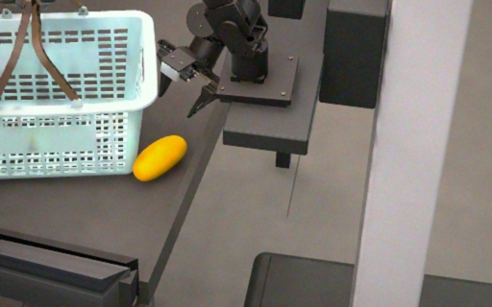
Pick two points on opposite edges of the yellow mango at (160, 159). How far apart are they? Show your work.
Real size ≈ 5.5 cm
Edges: (150, 145), (168, 169)
Size in the image = √((168 - 150)² + (169 - 145)²) = 30 px
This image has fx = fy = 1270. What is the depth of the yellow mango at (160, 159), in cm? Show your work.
Distance from the camera = focal length · real size / size in the image = 1270 · 5.5 / 30 = 232.8 cm
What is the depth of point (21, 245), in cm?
207.5
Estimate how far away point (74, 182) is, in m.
2.305
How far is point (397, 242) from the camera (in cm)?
241.8
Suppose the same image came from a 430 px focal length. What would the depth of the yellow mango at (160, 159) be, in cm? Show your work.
Distance from the camera = focal length · real size / size in the image = 430 · 5.5 / 30 = 78.8 cm
